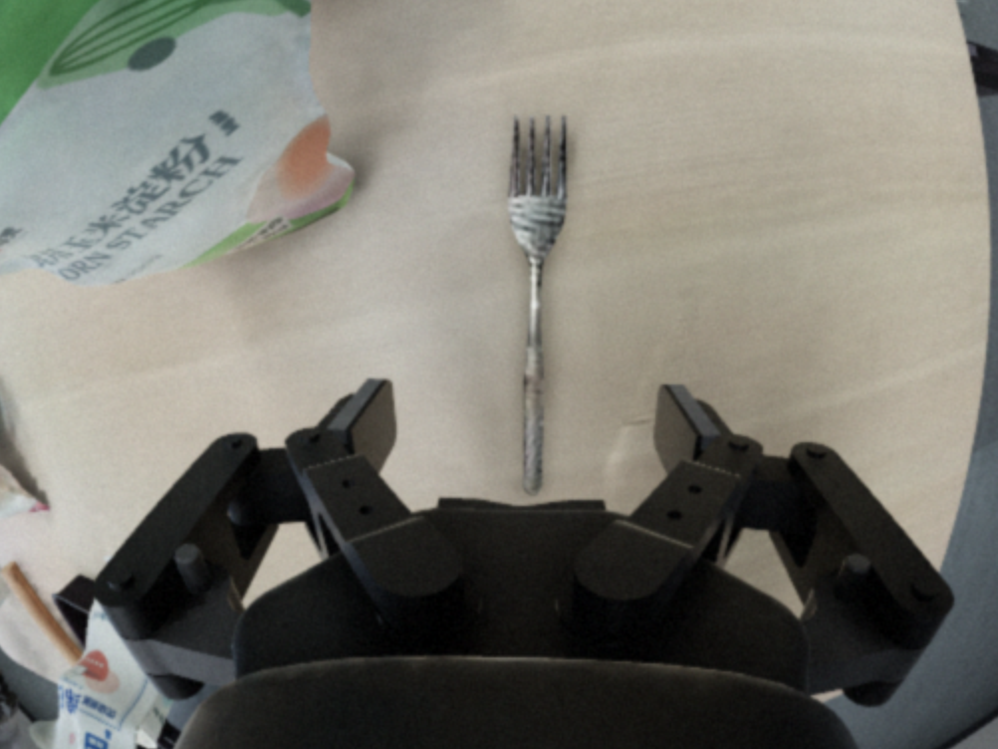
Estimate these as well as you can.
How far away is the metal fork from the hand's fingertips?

8.1 centimetres

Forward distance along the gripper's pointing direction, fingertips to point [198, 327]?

6.3 centimetres

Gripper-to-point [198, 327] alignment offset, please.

left 16.9 centimetres, up 1.1 centimetres

